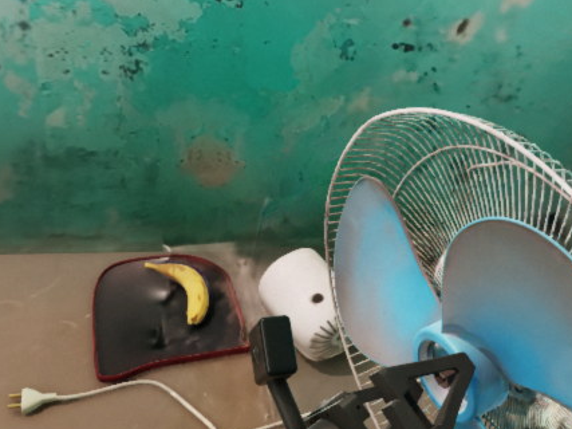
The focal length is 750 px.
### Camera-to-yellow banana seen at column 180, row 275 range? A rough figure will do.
Close to 116 centimetres.

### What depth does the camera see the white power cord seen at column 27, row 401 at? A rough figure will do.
It's 94 centimetres away.

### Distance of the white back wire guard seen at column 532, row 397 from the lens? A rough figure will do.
About 58 centimetres from the camera.

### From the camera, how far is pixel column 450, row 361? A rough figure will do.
Maybe 52 centimetres.

